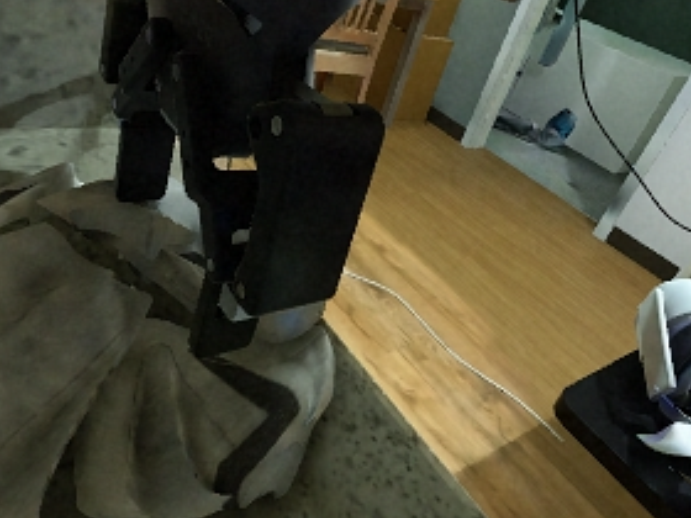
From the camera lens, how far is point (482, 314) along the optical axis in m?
1.86

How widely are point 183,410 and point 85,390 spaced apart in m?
0.04

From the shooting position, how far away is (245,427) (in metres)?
0.20

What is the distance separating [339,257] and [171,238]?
0.10 meters

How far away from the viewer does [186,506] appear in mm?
166

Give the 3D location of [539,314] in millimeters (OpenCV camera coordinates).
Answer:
(703, 194, 1957)

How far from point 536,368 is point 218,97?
1.73 meters

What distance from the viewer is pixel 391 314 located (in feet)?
5.66

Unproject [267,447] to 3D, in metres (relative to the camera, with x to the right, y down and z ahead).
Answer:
(-0.028, 0.068, 0.203)

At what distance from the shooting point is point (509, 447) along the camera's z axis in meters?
1.43

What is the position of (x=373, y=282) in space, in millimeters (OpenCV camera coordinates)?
(99, 72, 1821)

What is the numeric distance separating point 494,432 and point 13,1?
4.680 feet

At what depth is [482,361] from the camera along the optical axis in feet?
5.48

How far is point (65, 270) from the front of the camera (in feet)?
0.66

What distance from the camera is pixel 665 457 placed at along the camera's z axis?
0.45 meters

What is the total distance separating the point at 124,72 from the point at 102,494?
0.14m

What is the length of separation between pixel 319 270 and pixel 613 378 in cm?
46.2

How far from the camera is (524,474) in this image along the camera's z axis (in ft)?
4.51
